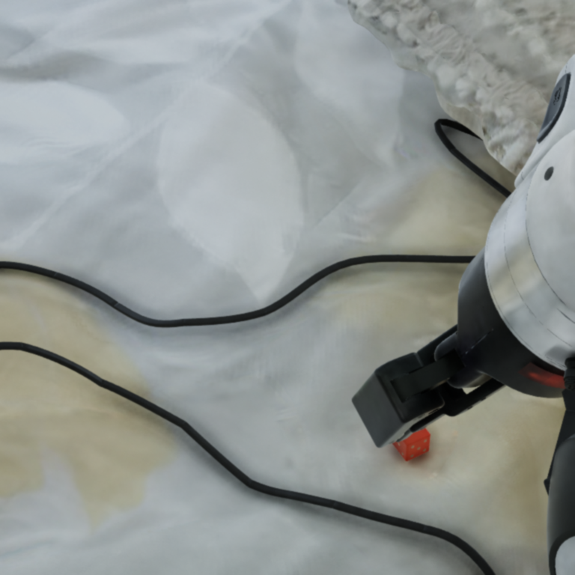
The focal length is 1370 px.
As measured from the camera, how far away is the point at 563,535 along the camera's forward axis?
0.398 meters

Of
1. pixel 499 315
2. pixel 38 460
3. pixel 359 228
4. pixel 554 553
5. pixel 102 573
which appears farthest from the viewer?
pixel 359 228

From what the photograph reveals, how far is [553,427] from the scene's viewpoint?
78.1 cm

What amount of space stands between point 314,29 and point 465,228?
0.735 feet

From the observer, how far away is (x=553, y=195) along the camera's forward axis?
0.478 metres

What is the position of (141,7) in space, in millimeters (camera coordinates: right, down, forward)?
(-110, -211, 1031)

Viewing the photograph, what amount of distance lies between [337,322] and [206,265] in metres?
0.094

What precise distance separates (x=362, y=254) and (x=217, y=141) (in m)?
0.141

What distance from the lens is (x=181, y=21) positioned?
3.353 ft

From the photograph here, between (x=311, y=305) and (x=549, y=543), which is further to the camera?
(x=311, y=305)

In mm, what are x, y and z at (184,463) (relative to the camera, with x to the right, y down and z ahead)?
(-58, 100, 777)

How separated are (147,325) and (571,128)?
381 millimetres

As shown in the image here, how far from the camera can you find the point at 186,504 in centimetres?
75.6

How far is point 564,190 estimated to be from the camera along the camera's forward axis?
46.9 cm

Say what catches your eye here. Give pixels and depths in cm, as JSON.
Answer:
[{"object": "black cord", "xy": [208, 446], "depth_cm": 77.5}]

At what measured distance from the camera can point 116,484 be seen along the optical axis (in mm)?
765

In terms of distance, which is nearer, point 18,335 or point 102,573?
point 102,573

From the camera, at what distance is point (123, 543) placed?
0.736 meters
